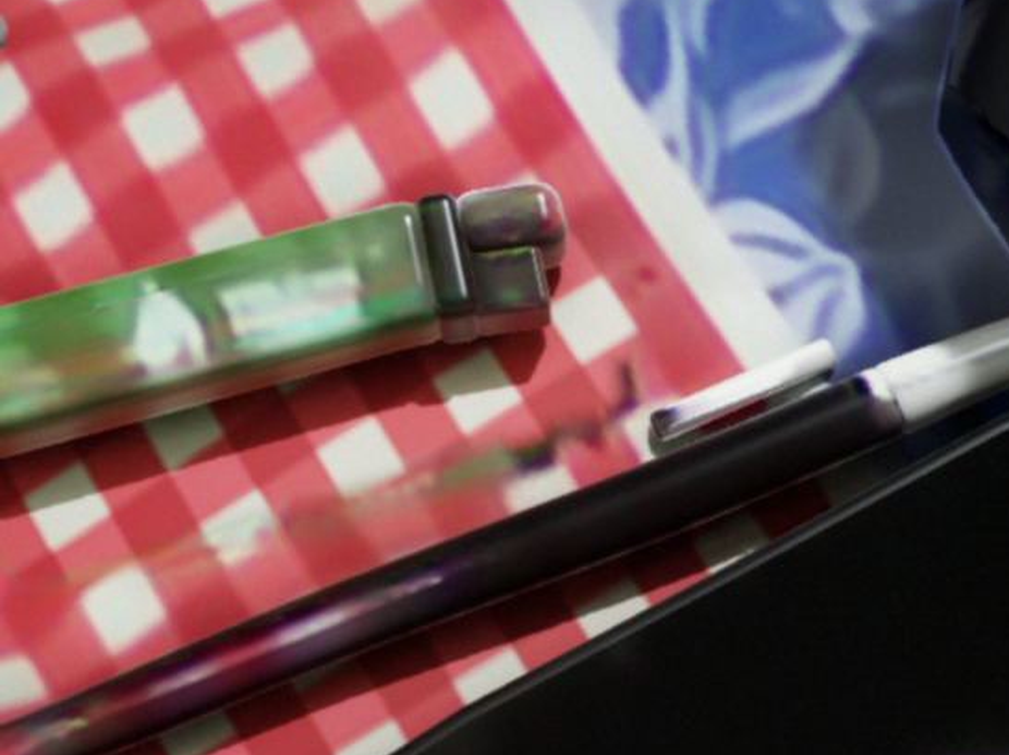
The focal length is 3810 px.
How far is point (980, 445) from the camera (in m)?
0.479
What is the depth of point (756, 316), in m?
0.498
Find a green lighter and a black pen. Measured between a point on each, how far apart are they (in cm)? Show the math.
Green lighter: pixel (117, 368), depth ≈ 48.4 cm
Black pen: pixel (817, 442), depth ≈ 48.3 cm
Difference in the image plane ≈ 9.0 cm
Depth difference = 48.4 − 48.3 = 0.1 cm
Straight-line distance = √(difference in the image plane² + depth difference²) = √(9.0² + 0.1²) = 9.0 cm
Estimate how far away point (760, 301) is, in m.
0.498
